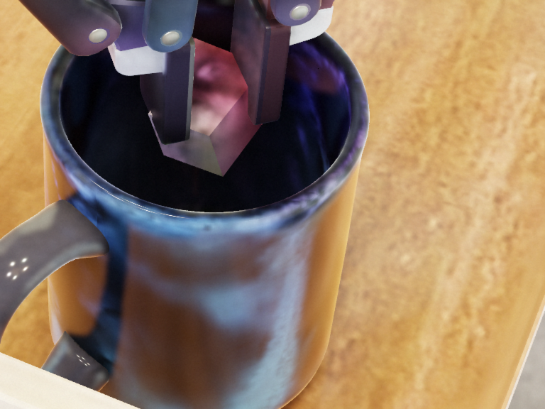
What's the range from the camera to the spot at column 311, row 324?

~47.2 cm

I'm trying to figure out if the spot at column 157, row 363 or the spot at column 520, row 223 is closer to the camera. Which?

The spot at column 157, row 363

how far the spot at column 311, row 324 from the spot at column 406, row 326

~5.8 cm

Can you tell if the spot at column 52, row 171 is closer to the camera than the spot at column 406, row 326? Return a boolean.

True

Give me the range from the camera to the spot at column 279, row 167.

~50.5 cm

how far away is the spot at column 520, row 223 from the spot at column 157, row 363

~14.4 cm

I want to know how far the spot at column 227, row 26 is from the camera.

~47.3 cm

